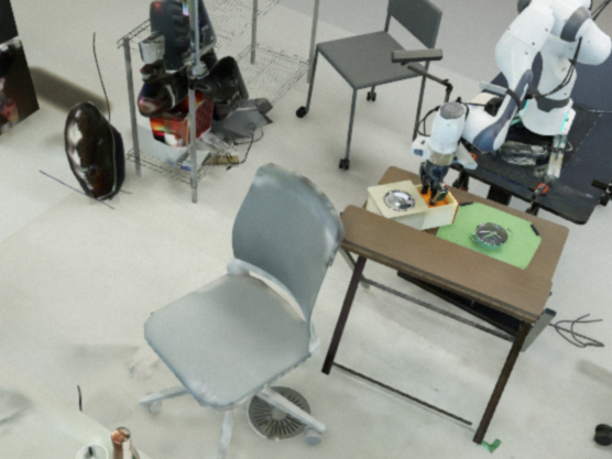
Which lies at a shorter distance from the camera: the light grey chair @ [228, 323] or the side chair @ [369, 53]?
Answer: That's the light grey chair.
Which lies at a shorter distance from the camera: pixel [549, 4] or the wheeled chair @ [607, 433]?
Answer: That's pixel [549, 4].
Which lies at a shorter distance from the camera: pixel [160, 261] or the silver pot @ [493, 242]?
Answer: That's the silver pot @ [493, 242].
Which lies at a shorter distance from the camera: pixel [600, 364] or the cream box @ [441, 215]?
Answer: That's the cream box @ [441, 215].
